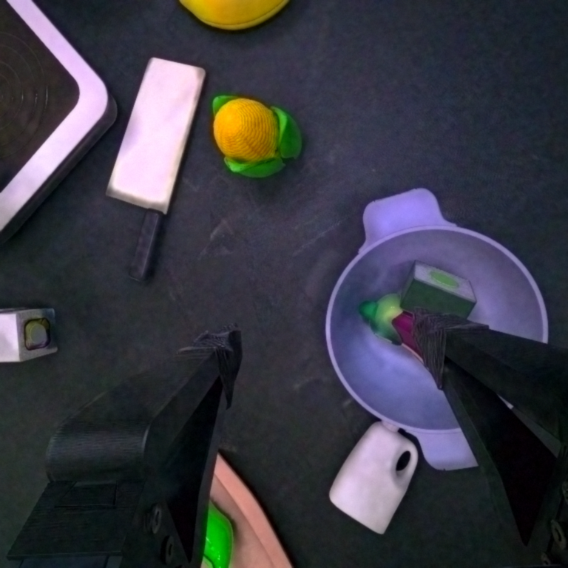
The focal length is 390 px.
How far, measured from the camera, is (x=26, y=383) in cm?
33.9

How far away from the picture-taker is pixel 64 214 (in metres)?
0.32

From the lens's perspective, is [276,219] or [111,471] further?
[276,219]

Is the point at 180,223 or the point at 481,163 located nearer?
the point at 481,163

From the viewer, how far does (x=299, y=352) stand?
0.952 feet

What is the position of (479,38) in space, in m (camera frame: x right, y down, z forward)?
(0.129, -0.162, 0.256)

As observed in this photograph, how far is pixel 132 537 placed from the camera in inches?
2.61

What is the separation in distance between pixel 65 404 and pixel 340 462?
235mm

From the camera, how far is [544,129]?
251 millimetres

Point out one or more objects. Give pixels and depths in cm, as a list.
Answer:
- white bottle (369, 504): 25.5 cm
- white cleaver (157, 104): 29.8 cm
- green corn husk leaf (289, 143): 24.5 cm

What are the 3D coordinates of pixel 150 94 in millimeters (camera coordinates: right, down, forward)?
(-103, -146, 299)

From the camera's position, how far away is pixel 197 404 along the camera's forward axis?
10.2cm

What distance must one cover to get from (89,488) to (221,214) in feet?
0.80

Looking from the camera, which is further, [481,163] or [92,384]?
[92,384]

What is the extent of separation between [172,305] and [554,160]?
11.28 inches

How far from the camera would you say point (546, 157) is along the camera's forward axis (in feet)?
0.83

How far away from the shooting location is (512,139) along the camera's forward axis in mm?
255

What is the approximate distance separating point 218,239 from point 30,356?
6.83 inches
